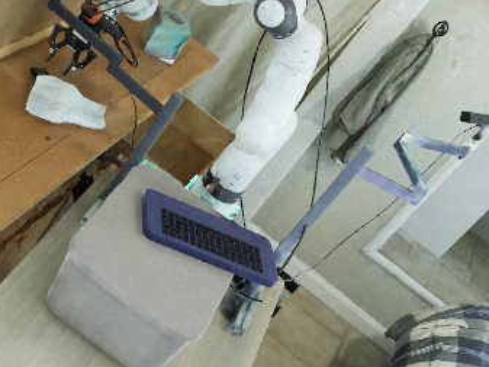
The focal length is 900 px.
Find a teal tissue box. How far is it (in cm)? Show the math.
Position in the image: (166, 31)
Endpoints: (153, 54), (178, 13)
Size in the image = √((178 − 153)² + (54 − 13)²) = 48 px
Real size ≈ 16.5 cm
Distance from the camera = focal length × real size / size in the image = 900 × 16.5 / 48 = 309.4 cm
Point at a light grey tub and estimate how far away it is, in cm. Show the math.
Position in the image: (144, 276)
Endpoints: (83, 224), (211, 317)
Size in the image = √((211 − 83)² + (317 − 224)²) = 158 px
Real size ≈ 35.5 cm
Distance from the camera = focal length × real size / size in the image = 900 × 35.5 / 158 = 202.2 cm
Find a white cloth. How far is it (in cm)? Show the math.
Position in the image: (52, 106)
Endpoints: (30, 90), (104, 119)
Size in the image = √((104 − 30)² + (119 − 90)²) = 79 px
Real size ≈ 22.0 cm
Distance from the camera = focal length × real size / size in the image = 900 × 22.0 / 79 = 250.6 cm
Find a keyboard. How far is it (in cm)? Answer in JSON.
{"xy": [164, 212], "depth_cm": 217.2}
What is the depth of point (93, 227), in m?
2.032
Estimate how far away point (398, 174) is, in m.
3.717
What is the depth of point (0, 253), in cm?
239.6
